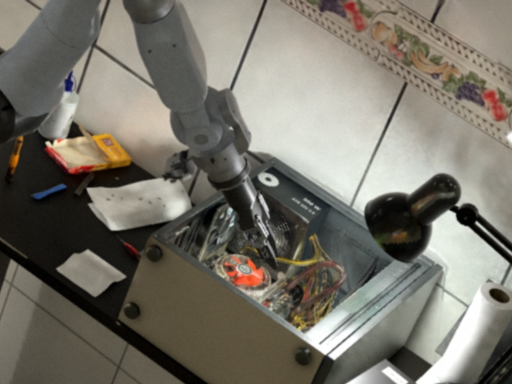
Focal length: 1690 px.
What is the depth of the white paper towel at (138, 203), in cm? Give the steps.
Physical size ~ 19.3 cm
Opposite edges: (91, 210), (188, 197)
Size in the image = sqrt((188 - 91)**2 + (210 - 197)**2) = 98 px
Depth = focal length * physical size / size in the image = 1690 * 19.3 / 98 = 332.8 cm
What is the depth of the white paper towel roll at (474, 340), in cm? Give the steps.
Physical size ~ 18.8 cm
Opposite edges: (452, 381), (504, 286)
Size in the image = sqrt((504 - 452)**2 + (381 - 286)**2) = 108 px
Depth = focal length * physical size / size in the image = 1690 * 18.8 / 108 = 294.2 cm
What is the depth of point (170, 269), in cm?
279.8
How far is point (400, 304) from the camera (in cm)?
287.1
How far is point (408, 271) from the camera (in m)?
2.970
